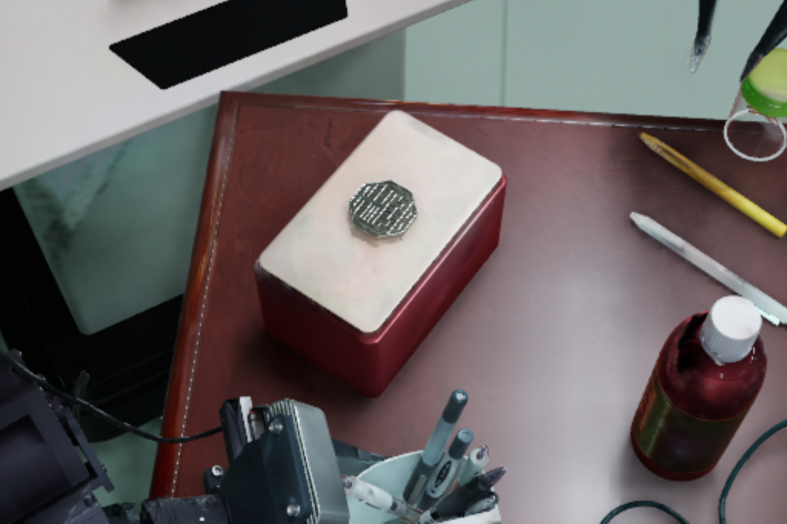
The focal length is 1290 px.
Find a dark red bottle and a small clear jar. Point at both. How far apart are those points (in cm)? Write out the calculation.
Dark red bottle: at (689, 397), depth ≈ 72.5 cm
Small clear jar: at (741, 132), depth ≈ 93.8 cm
Offset across the image ≈ 18.5 cm
Depth offset = 93.8 − 72.5 = 21.3 cm
Distance = √(offset across the image² + depth offset²) = √(18.5² + 21.3²) = 28.2 cm
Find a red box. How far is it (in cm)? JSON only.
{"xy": [343, 360], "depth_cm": 81.8}
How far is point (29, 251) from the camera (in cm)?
149.0
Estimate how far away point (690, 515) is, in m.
0.812
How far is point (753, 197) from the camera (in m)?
0.940
